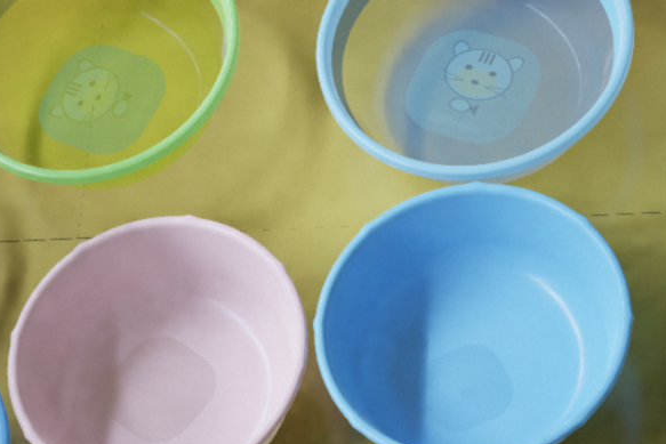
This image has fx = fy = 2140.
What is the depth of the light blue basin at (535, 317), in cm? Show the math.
Physical size ≈ 34.7 cm
Opposite edges: (338, 258), (608, 393)
Size in pixels = sqrt((608 - 338)^2 + (393 - 258)^2) = 302 px
Depth = focal length * physical size / size in pixels = 2140 * 34.7 / 302 = 245.9 cm
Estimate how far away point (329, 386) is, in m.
2.350
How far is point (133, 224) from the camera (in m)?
2.495
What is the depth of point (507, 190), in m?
2.410
